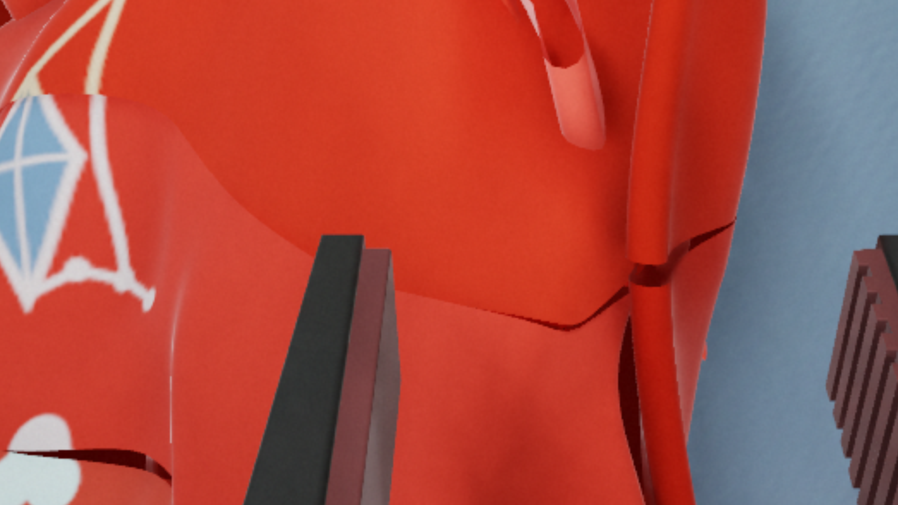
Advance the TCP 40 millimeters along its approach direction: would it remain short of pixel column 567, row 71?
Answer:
yes
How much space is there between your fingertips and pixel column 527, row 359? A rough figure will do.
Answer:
approx. 5 centimeters
